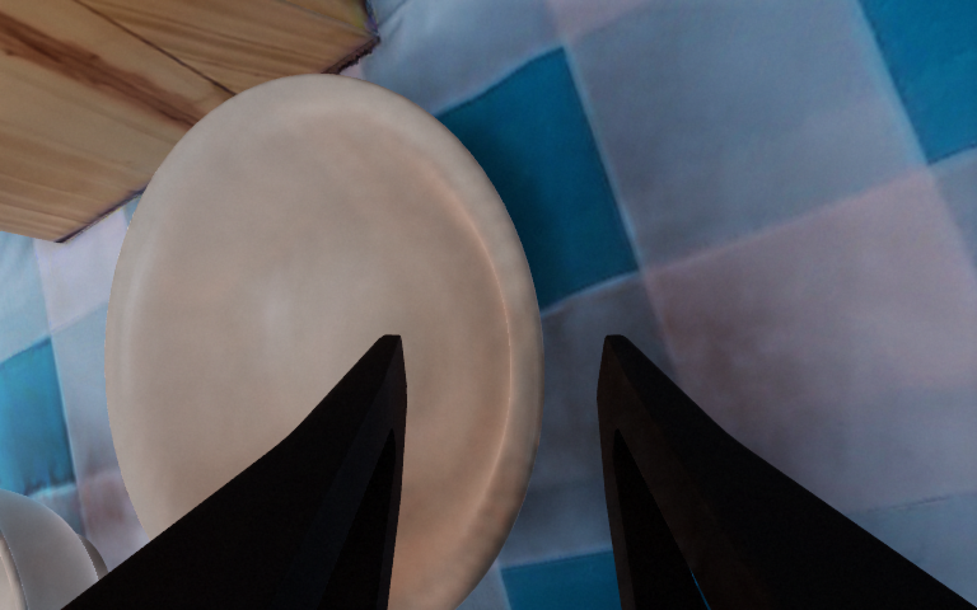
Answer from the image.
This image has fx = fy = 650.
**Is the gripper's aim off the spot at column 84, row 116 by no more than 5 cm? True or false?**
false

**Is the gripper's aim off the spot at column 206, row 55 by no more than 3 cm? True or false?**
false

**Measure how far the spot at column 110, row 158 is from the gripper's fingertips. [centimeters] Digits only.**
15.4

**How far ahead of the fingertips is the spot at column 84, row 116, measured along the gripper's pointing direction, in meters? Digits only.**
0.087

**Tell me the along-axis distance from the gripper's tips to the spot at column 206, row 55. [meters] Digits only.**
0.087

